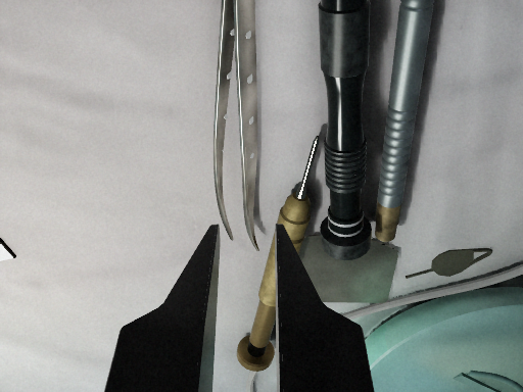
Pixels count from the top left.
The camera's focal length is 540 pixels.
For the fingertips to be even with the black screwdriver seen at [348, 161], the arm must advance forty-two millimetres.
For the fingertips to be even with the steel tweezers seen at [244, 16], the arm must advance forty-six millimetres.
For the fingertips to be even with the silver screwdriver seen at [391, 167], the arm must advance forty-eight millimetres.
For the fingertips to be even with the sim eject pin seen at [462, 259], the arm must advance sixty millimetres.
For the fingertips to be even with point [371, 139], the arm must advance fifty-five millimetres.
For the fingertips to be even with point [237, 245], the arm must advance sixty millimetres.
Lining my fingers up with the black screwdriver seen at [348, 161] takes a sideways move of twenty-eight millimetres to the right.
